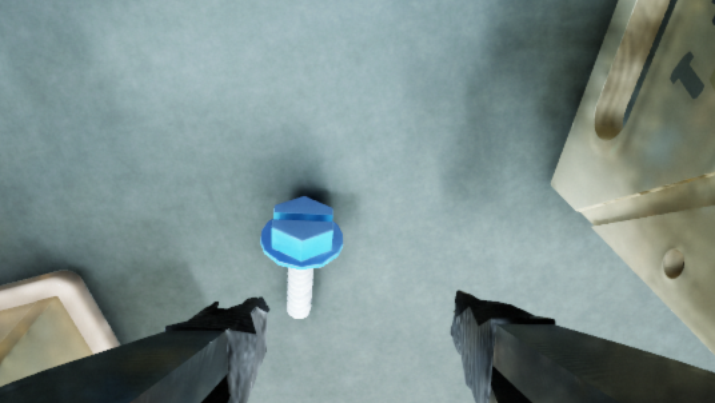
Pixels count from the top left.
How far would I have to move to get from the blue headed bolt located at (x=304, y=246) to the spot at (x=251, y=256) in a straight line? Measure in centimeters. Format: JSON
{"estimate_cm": 4.8}
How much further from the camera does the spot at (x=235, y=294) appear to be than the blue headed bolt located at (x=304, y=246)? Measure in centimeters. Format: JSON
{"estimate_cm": 4.6}
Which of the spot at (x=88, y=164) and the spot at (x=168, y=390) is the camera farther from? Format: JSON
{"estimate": "spot at (x=88, y=164)"}
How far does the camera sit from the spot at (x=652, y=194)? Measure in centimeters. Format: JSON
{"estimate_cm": 15.8}
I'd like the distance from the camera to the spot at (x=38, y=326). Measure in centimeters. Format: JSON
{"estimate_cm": 20.8}
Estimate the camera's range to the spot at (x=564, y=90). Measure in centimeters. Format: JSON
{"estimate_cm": 20.7}
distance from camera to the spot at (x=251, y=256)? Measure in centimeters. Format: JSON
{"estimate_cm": 23.3}
